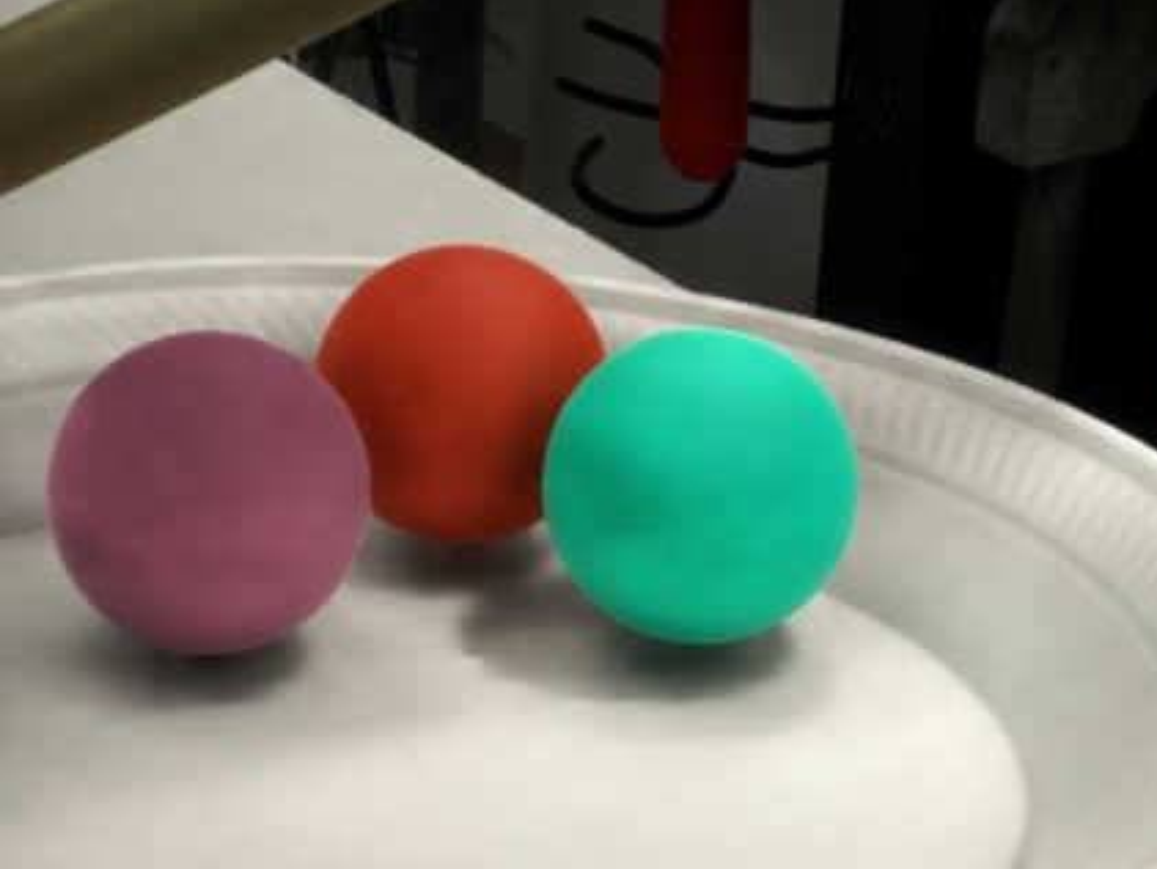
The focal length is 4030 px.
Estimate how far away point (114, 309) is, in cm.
55.5
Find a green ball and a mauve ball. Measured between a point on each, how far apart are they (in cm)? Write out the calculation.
Green ball: pixel (693, 424), depth: about 49.3 cm
Mauve ball: pixel (210, 534), depth: about 47.9 cm
Gap in the image plane: about 5.9 cm
Depth gap = 49.3 - 47.9 = 1.4 cm
Distance = sqrt(gap in the image plane^2 + depth gap^2) = sqrt(5.9^2 + 1.4^2) = 6.1 cm
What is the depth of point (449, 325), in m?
0.52
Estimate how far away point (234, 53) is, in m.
0.23
